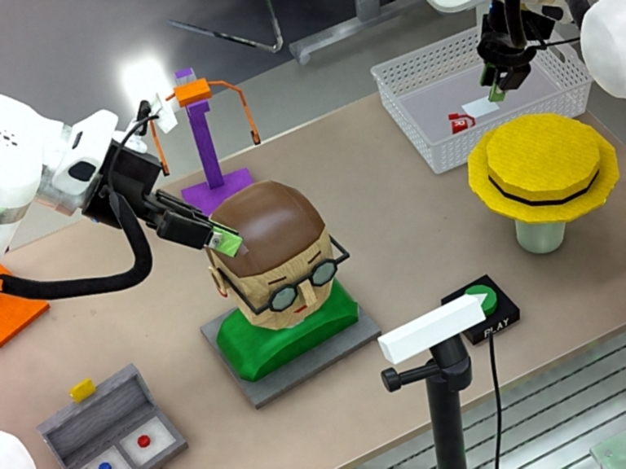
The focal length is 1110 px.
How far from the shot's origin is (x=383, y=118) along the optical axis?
5.930 ft

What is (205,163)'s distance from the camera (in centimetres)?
169.4

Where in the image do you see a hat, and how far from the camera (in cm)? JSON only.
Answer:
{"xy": [509, 172], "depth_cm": 145.0}

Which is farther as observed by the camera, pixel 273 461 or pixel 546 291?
pixel 546 291

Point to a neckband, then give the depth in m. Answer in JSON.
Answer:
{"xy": [200, 89], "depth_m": 1.525}

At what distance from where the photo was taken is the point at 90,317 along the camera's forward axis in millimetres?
1613

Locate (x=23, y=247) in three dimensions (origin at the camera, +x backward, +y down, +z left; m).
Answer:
(-1.726, 0.021, 0.450)

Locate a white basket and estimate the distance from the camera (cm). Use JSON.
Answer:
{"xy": [416, 103], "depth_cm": 181.7}

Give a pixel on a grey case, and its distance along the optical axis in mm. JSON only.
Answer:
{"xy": [83, 422], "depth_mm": 1439}

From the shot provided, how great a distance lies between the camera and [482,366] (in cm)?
146.5

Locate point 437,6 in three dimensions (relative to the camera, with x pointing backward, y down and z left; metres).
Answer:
(-1.996, -0.409, -0.223)

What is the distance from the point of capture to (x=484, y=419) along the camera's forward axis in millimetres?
1582

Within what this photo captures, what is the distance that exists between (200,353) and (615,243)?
60.5 cm

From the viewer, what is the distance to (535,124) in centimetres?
150.1

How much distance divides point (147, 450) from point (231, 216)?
1.096 ft

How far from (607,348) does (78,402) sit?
76.2cm

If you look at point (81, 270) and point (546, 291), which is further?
point (81, 270)

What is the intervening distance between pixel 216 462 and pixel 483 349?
0.382m

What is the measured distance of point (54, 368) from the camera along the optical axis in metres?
1.561

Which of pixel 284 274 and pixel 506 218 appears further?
pixel 506 218

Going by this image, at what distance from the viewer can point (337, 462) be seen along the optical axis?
4.593ft

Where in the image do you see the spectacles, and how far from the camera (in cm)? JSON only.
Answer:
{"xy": [319, 272], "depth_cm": 136.0}
